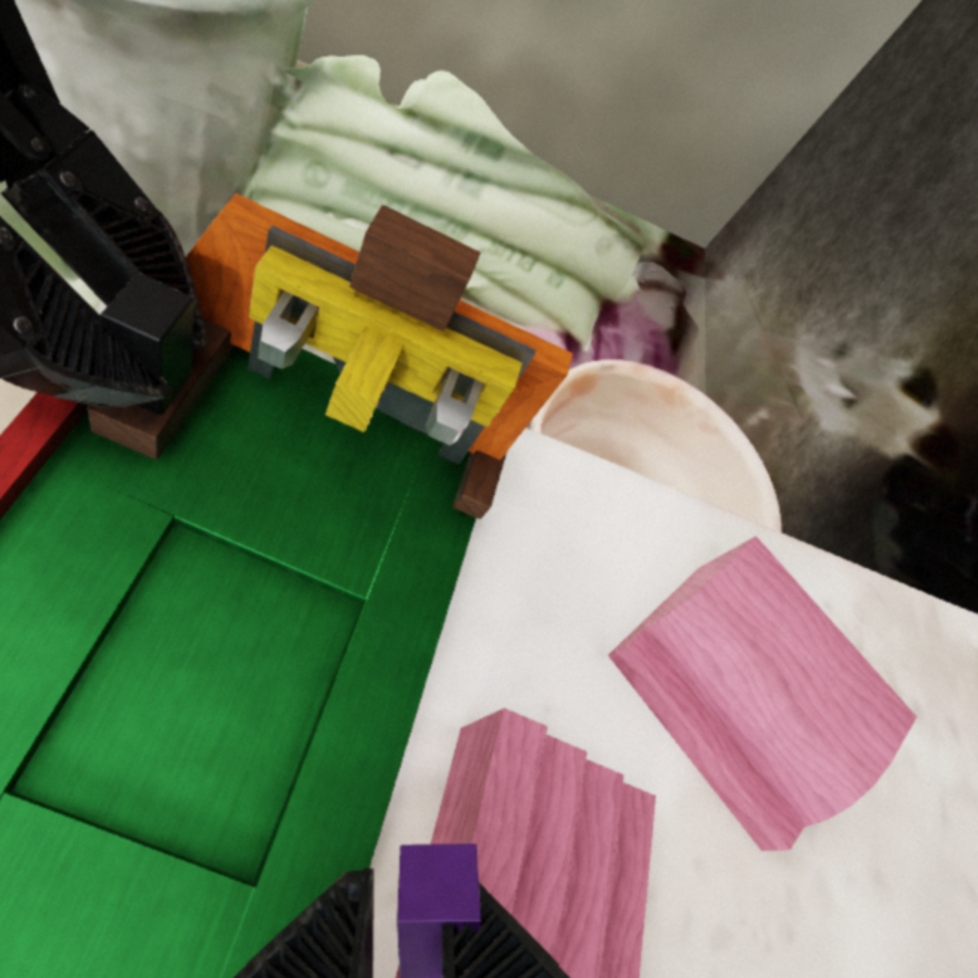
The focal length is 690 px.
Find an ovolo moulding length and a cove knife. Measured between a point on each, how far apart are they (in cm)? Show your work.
Ovolo moulding length: pixel (790, 679), depth ≈ 26.2 cm
Cove knife: pixel (407, 257), depth ≈ 20.5 cm
Gap across the image ≈ 20.5 cm
Depth gap = 26.2 − 20.5 = 5.7 cm
Total distance = √(gap across the image² + depth gap²) = √(20.5² + 5.7²) = 21.3 cm
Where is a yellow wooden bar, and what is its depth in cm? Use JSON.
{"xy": [392, 337], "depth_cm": 22.4}
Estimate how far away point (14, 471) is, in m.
0.223
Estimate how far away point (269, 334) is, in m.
0.213
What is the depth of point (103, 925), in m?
0.182
